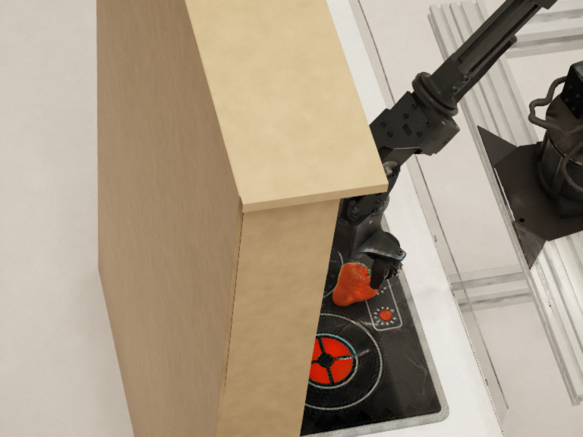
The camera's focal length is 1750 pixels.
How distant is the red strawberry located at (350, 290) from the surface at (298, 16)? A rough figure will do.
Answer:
0.4 m
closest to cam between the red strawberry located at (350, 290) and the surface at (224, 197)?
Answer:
the surface at (224, 197)
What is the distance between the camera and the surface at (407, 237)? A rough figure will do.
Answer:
1.8 m
